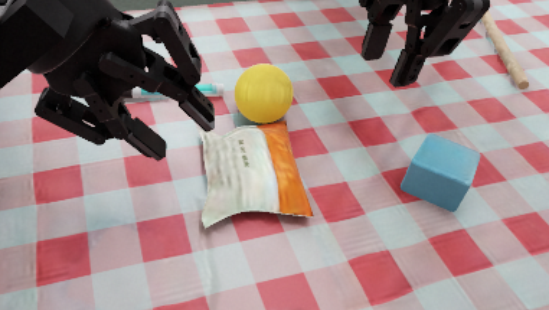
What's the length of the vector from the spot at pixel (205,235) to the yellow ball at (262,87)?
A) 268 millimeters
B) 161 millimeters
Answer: B)
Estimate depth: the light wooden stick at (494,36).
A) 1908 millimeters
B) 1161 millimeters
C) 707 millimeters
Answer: C)
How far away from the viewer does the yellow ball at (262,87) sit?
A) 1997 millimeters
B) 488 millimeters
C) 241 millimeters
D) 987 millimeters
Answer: B)
